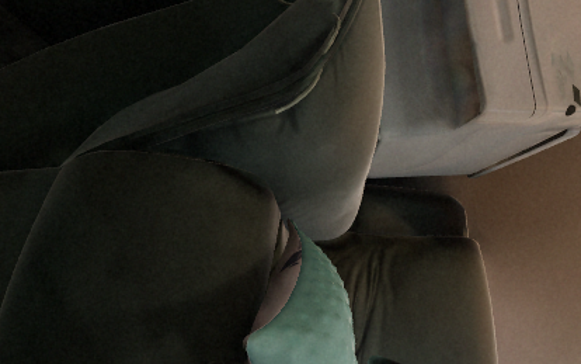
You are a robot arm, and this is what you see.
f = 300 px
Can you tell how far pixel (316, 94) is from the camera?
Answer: ~0.243 m
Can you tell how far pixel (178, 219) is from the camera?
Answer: ~0.222 m
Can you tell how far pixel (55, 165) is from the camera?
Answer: ~0.334 m
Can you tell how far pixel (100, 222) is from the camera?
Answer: ~0.206 m
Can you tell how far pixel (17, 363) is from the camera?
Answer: ~0.180 m
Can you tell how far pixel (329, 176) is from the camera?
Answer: ~0.321 m
